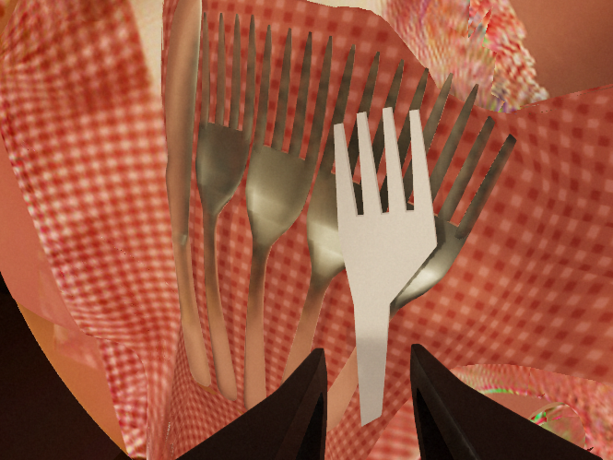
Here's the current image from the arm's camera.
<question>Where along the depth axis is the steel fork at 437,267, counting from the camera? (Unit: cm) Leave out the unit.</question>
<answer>9.9</answer>
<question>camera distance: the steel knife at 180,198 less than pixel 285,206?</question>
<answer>No</answer>
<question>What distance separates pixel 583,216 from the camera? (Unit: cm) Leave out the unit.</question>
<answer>6.3</answer>
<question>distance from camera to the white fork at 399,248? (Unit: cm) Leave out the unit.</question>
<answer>9.2</answer>
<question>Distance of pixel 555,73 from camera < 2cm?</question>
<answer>No</answer>
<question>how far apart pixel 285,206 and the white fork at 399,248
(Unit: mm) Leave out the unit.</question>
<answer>42</answer>
